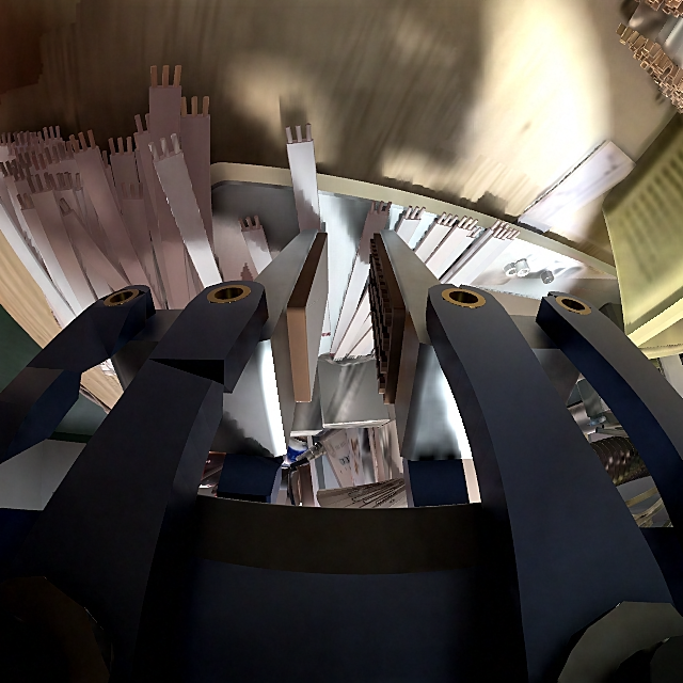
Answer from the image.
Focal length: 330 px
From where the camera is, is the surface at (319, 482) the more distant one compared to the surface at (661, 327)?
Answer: yes
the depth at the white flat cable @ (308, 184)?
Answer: about 81 mm
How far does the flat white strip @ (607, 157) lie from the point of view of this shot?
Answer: about 86 mm
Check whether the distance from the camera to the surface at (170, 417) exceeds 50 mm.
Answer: no
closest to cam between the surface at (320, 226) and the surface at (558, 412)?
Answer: the surface at (558, 412)
